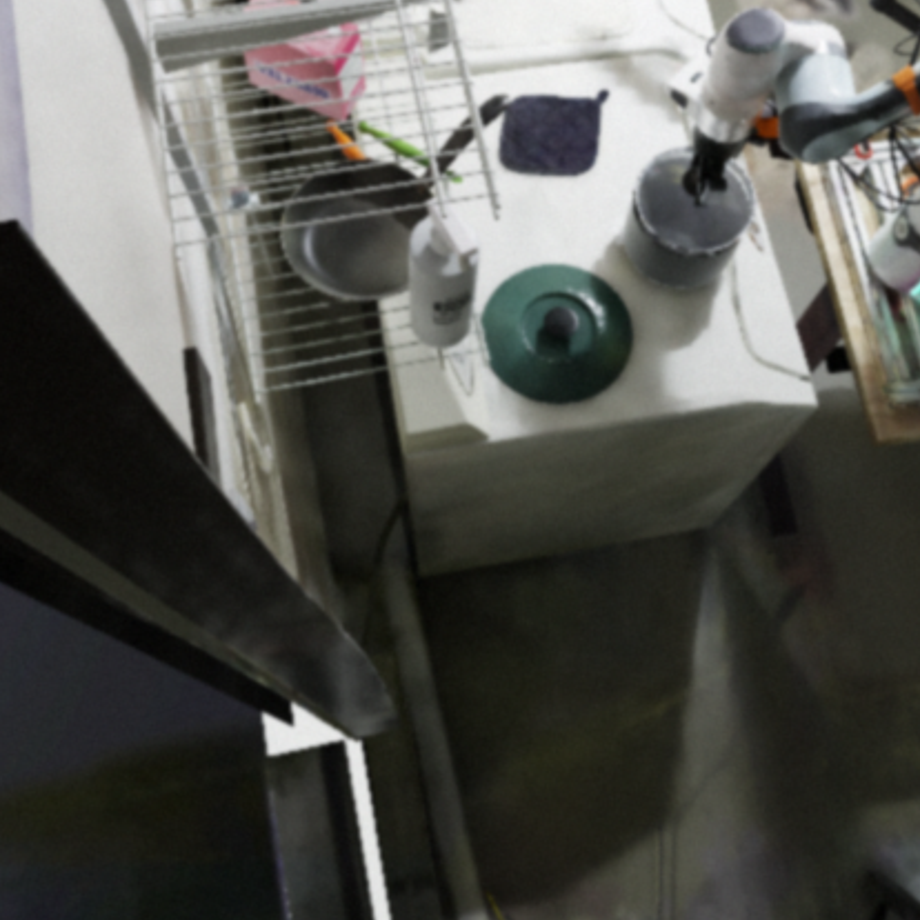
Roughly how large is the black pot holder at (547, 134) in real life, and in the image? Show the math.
Real size ≈ 17.2 cm
Edge pixels: (500, 132), (600, 132)
Size in pixels = 600 − 500 = 100 px
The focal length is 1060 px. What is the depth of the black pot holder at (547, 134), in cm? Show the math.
Depth = focal length × real size / size in pixels = 1060 × 17.2 / 100 = 182.3 cm
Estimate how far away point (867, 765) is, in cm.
236.1
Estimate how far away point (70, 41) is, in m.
0.810
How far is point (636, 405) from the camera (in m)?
1.668
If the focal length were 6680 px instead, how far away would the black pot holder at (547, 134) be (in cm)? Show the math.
Depth = focal length × real size / size in pixels = 6680 × 17.2 / 100 = 1149.0 cm
